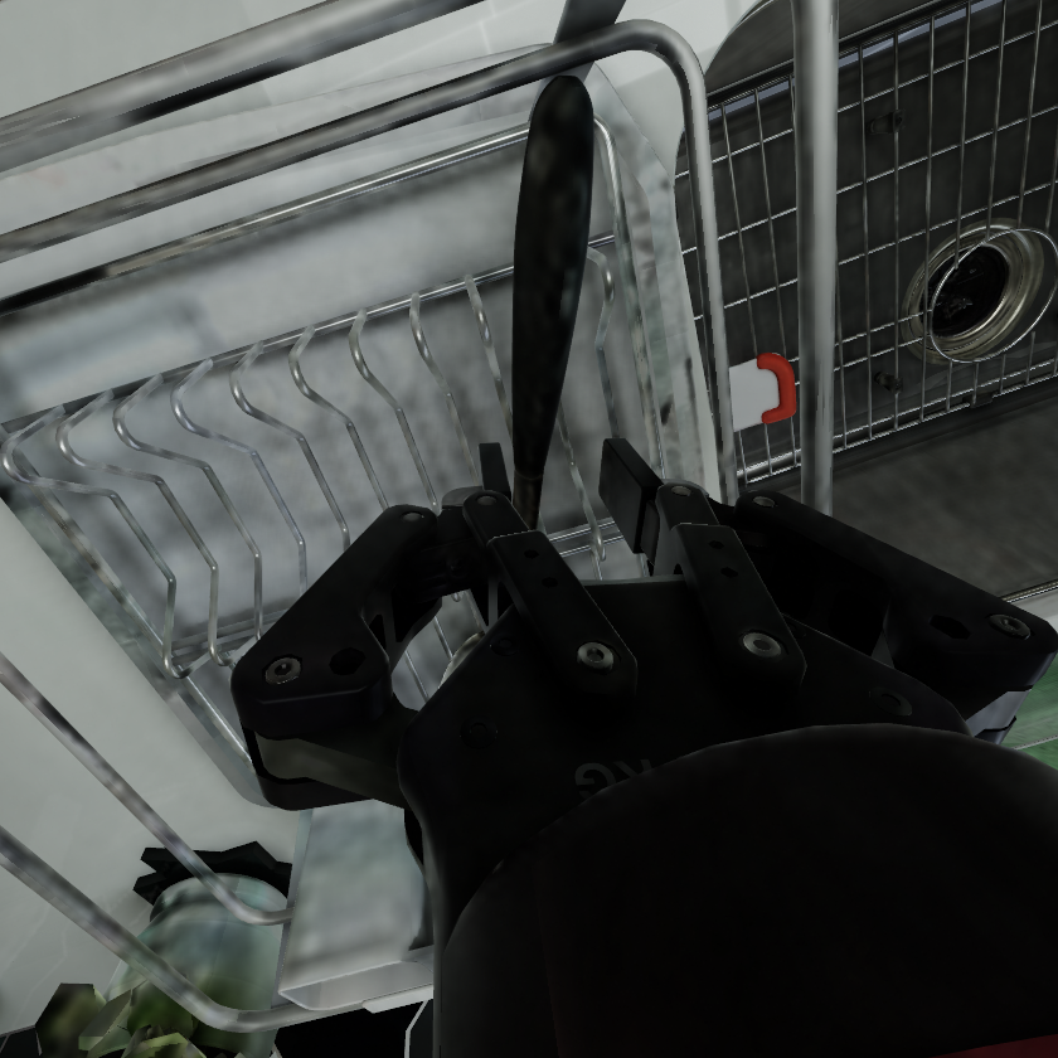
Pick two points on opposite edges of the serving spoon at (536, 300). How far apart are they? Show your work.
True size ≈ 2.1 cm
Edge pixels: (512, 298), (577, 305)
Size in the image = sqrt((577 - 512)^2 + (305 - 298)^2) = 65 px
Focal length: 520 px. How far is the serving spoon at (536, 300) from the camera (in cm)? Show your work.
Depth = focal length * true size / size in the image = 520 * 2.1 / 65 = 16.8 cm
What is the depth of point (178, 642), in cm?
28.6
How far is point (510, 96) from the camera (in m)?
0.207
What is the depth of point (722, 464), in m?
0.191
